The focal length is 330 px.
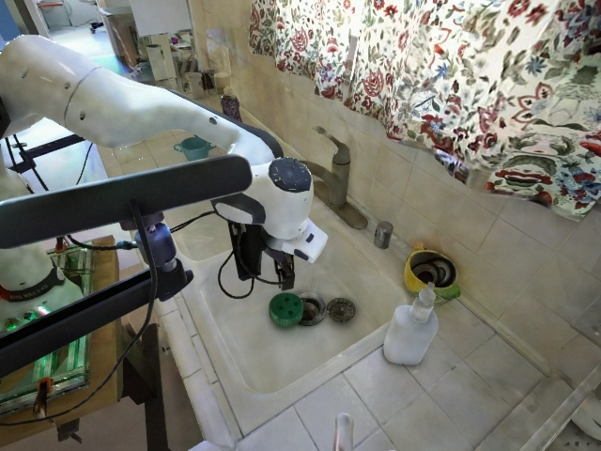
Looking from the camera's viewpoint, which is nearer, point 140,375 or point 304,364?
point 304,364

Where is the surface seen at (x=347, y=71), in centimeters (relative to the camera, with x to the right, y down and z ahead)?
(12.0, -38.9, 82.6)

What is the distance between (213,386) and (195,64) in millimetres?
1586

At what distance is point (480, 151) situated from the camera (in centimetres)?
50.6

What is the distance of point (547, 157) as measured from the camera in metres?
0.468

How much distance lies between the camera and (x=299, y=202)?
509mm

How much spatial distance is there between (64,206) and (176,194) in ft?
0.222

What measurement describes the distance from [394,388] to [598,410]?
301 mm

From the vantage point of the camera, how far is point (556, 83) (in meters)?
0.412

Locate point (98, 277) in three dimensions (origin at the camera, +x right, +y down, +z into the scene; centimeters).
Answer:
(-64.7, 16.7, 104.0)

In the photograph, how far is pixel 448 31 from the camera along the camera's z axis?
519 millimetres

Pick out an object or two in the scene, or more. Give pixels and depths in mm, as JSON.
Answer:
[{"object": "yellow green container", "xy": [423, 253], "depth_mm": 790}, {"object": "faucet", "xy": [336, 183], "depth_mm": 929}, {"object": "white bottle", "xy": [411, 339], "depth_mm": 586}, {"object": "green scalloped disc", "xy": [285, 307], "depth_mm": 931}]

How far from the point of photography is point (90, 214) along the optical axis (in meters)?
0.215

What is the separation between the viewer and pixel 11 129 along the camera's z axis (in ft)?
1.617

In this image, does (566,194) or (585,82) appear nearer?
(585,82)

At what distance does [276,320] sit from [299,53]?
2.469ft

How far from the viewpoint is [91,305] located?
276 mm

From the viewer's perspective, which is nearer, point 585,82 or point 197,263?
point 585,82
